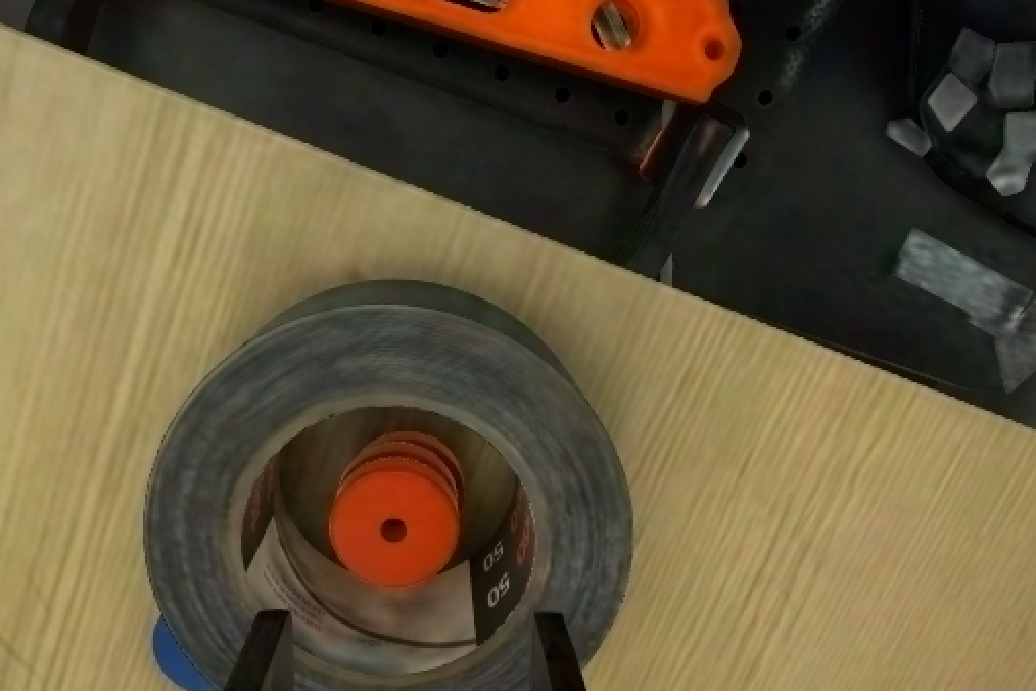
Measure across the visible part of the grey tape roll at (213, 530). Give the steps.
True size ≈ 12.6 cm
Edge pixels: (206, 679), (569, 376)
Size in the image = sqrt((569 - 206)^2 + (679 - 376)^2) = 473 px
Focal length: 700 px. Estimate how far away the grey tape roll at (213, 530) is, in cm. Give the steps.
Distance = focal length * true size / size in the image = 700 * 12.6 / 473 = 18.6 cm
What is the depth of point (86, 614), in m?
0.238
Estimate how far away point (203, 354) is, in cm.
22.0
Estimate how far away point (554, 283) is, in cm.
21.6
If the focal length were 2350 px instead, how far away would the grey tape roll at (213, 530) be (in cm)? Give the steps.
Distance = focal length * true size / size in the image = 2350 * 12.6 / 473 = 62.6 cm
